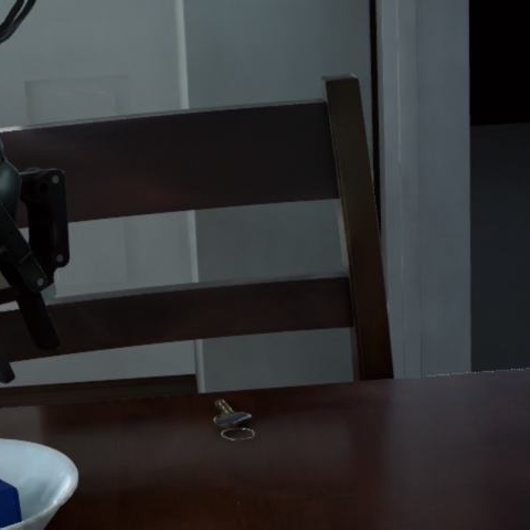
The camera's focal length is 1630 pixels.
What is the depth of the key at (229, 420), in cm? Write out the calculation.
Real span ≈ 2.2 cm
Edge pixels: (214, 420), (247, 420)
Span in the image = 247 − 214 = 33 px
Distance from the camera = focal length × real span ÷ span in the image = 1630 × 2.2 ÷ 33 = 108.7 cm
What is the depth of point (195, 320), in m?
1.22
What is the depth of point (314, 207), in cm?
278.1
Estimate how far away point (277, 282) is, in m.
1.21
